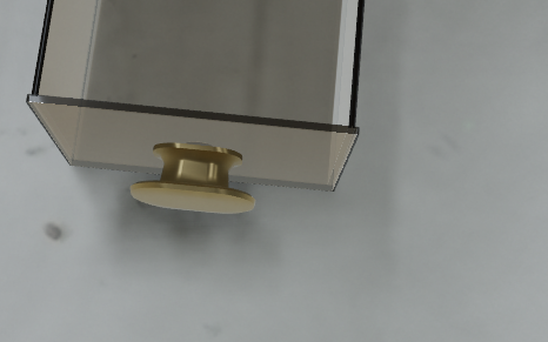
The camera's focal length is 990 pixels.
- the translucent plastic box located at (198,9) camera distance: 30 cm
- point (399,106) range from camera: 29 cm
- point (8,79) or point (199,185) farther away: point (8,79)
- point (419,57) z distance from camera: 30 cm
- point (485,175) range from camera: 29 cm
- point (313,292) range from camera: 28 cm
